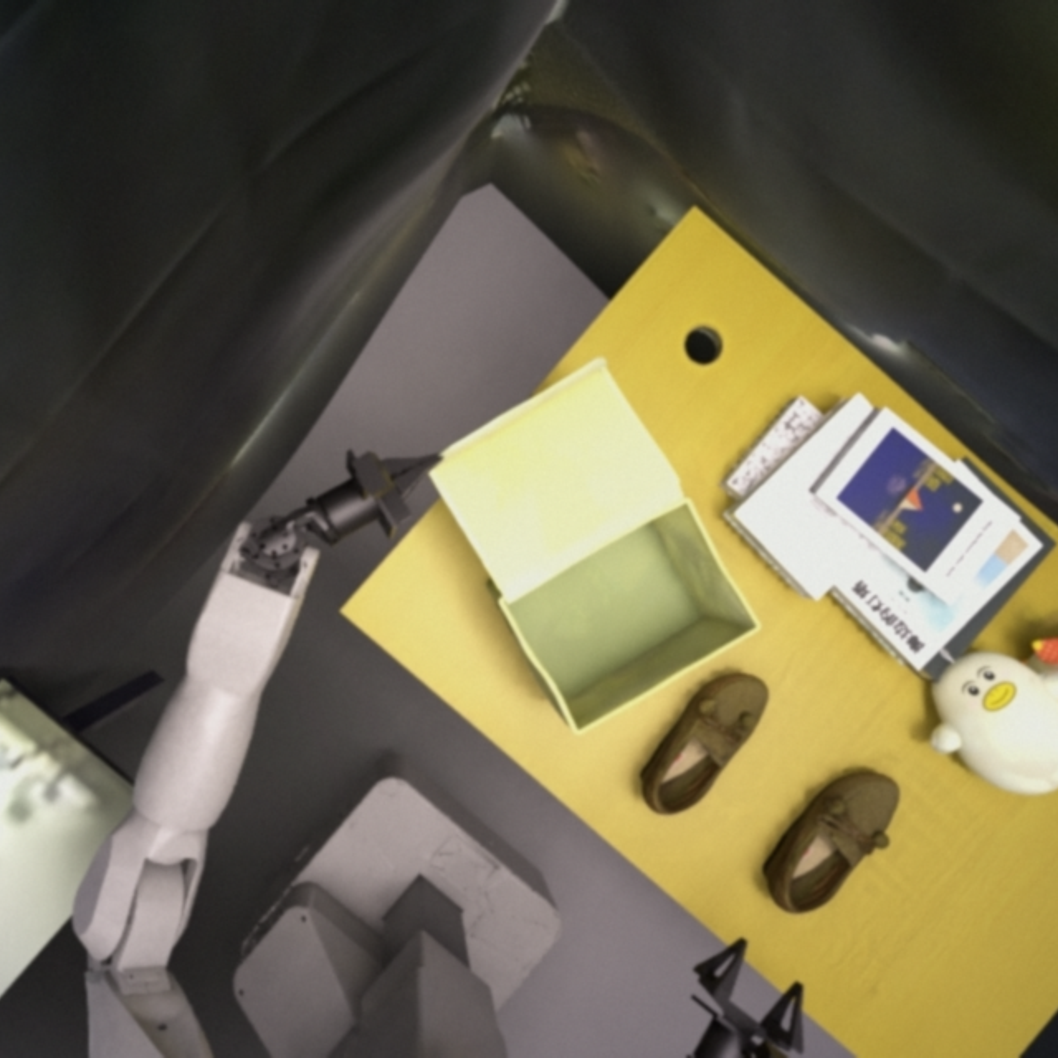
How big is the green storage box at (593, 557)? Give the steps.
Actual size ≈ 39.5 cm
Endpoints: (510, 410), (666, 684)
Size in pixels = √((666 − 510)² + (684 − 410)²) = 315 px
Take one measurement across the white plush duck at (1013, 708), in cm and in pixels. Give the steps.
Actual size ≈ 17.3 cm
Endpoints: (996, 786), (1023, 664)
Size in pixels = √((1023 − 996)² + (786 − 664)²) = 125 px
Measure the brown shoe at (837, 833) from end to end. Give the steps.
Actual size ≈ 23.4 cm
Endpoints: (770, 895), (894, 781)
Size in pixels = √((894 − 770)² + (895 − 781)²) = 168 px
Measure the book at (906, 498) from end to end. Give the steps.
Actual size ≈ 23.8 cm
Endpoints: (843, 447), (983, 561)
Size in pixels = √((983 − 843)² + (561 − 447)²) = 181 px
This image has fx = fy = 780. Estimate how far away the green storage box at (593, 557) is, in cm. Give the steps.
Distance = focal length × actual size ÷ size in pixels = 780 × 39.5 ÷ 315 = 97.8 cm
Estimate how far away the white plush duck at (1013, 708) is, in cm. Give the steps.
Distance = focal length × actual size ÷ size in pixels = 780 × 17.3 ÷ 125 = 108.0 cm
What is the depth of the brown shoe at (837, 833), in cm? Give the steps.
Distance = focal length × actual size ÷ size in pixels = 780 × 23.4 ÷ 168 = 108.6 cm
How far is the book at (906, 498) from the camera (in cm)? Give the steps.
Distance = focal length × actual size ÷ size in pixels = 780 × 23.8 ÷ 181 = 102.6 cm
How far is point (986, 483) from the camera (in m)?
1.10
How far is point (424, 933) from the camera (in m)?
1.33
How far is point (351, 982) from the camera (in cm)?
143.1
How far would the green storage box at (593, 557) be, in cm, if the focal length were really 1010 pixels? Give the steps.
Distance = focal length × actual size ÷ size in pixels = 1010 × 39.5 ÷ 315 = 126.7 cm
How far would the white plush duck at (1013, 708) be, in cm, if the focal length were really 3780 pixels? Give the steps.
Distance = focal length × actual size ÷ size in pixels = 3780 × 17.3 ÷ 125 = 523.2 cm
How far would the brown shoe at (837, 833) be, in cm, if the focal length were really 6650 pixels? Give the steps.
Distance = focal length × actual size ÷ size in pixels = 6650 × 23.4 ÷ 168 = 926.2 cm
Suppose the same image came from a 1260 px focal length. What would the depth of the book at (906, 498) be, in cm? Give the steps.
Distance = focal length × actual size ÷ size in pixels = 1260 × 23.8 ÷ 181 = 165.7 cm
